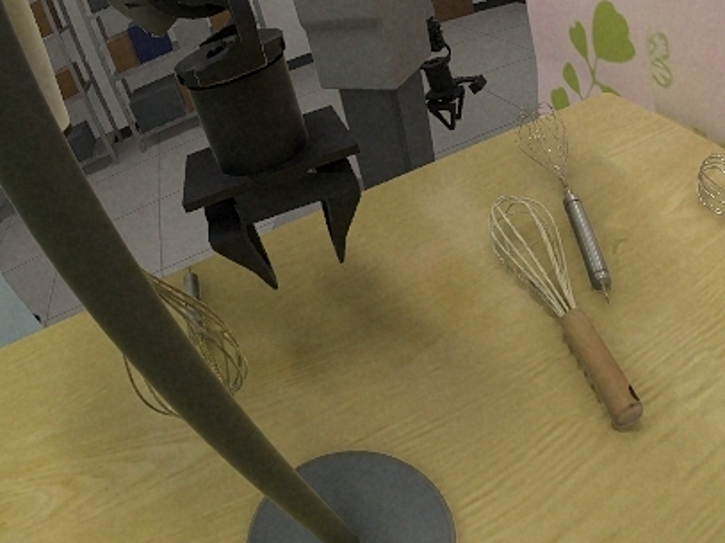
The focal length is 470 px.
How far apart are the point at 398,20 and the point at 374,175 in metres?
0.318

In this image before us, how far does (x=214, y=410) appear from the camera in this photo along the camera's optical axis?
0.139m

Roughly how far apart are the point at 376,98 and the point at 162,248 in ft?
4.755

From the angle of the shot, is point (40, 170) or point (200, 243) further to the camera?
point (200, 243)

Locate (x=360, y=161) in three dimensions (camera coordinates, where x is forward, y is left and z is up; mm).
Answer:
(903, 3, 215)

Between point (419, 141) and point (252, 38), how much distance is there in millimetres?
713

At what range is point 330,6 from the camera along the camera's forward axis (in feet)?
2.122

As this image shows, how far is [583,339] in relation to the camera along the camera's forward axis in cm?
32.6

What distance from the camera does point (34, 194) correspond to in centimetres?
7.9

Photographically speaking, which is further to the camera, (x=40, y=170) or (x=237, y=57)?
(x=237, y=57)

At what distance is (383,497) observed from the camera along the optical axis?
30.1cm

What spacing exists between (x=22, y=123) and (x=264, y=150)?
0.174 metres

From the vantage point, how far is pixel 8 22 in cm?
6.3

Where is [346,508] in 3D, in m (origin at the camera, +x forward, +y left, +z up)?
(0.300, 0.011, -0.165)

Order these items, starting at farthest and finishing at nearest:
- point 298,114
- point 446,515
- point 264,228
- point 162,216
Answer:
point 162,216
point 264,228
point 446,515
point 298,114

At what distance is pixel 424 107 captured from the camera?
33.86 inches

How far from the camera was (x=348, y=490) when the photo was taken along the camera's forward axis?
0.310 metres
